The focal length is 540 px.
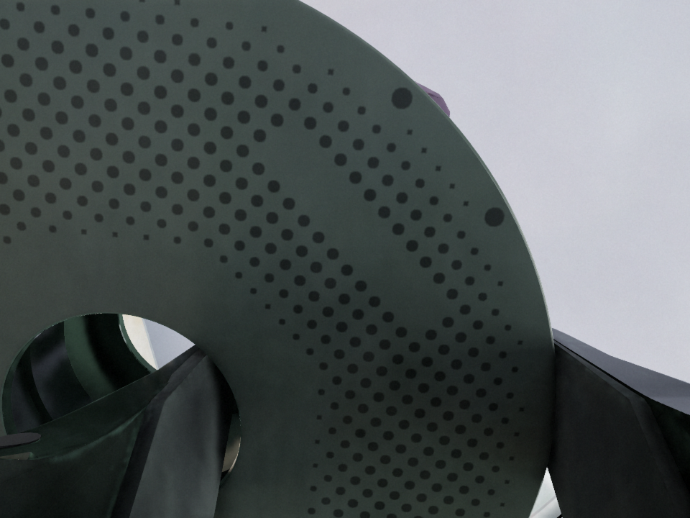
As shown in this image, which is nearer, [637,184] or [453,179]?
[453,179]

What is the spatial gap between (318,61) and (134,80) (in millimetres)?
36

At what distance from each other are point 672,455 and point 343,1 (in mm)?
775

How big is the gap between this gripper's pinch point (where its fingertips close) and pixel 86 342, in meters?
0.107

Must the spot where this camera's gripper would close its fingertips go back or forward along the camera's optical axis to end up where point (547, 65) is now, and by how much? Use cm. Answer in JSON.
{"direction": "forward", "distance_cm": 61.6}

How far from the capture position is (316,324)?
0.388 feet

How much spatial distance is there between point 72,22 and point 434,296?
0.292 ft

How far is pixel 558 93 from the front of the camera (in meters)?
0.762

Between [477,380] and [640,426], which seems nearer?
[640,426]

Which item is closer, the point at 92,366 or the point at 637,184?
the point at 92,366

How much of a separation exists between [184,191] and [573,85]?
0.775 meters

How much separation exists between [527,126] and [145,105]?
0.744 meters

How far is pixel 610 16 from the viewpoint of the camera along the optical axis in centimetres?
74.8

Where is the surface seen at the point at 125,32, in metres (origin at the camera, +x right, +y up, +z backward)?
(-0.041, 0.043, -0.102)

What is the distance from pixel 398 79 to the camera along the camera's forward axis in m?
0.104

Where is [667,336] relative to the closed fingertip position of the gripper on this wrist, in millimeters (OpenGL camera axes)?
(473, -100, -663)

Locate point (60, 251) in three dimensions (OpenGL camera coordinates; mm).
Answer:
(-60, 2, -115)

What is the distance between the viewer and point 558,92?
0.762 metres

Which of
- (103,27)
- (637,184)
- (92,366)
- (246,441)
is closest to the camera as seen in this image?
(103,27)

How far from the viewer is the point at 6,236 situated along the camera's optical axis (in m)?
0.114

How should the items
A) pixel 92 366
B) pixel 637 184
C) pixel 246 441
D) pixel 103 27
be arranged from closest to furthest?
pixel 103 27 < pixel 246 441 < pixel 92 366 < pixel 637 184

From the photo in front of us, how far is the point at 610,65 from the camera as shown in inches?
29.78

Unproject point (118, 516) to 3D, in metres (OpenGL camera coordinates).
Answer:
(-0.033, -0.038, -0.079)

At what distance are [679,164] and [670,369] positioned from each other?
11.97 inches

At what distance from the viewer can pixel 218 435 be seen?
13.0cm

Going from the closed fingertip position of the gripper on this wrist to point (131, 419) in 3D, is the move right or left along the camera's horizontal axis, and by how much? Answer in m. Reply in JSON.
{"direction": "left", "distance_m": 0.042}

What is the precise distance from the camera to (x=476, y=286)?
4.52 inches
